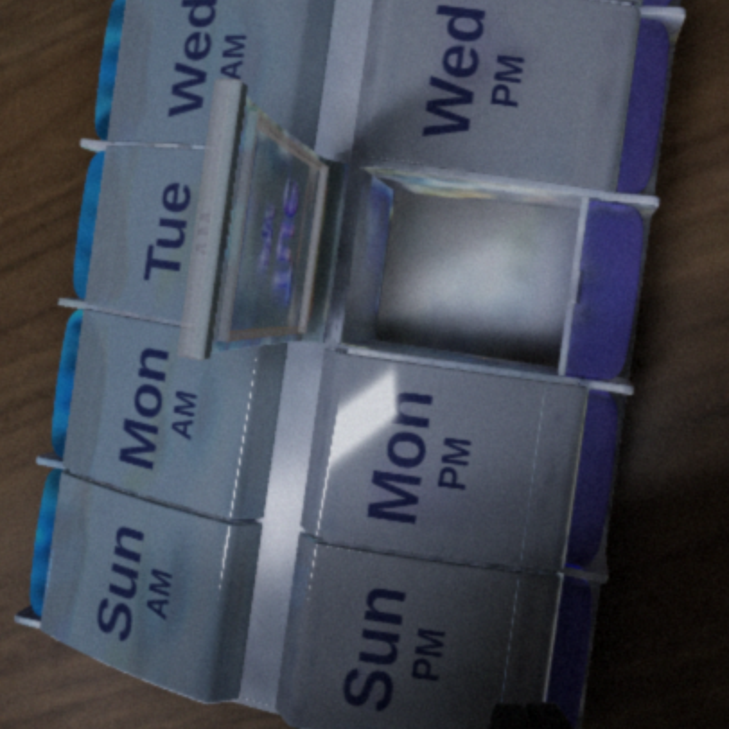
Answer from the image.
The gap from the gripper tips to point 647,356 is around 2.7 inches.
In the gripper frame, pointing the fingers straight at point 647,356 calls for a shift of 1.2 inches right and 1.0 inches up.
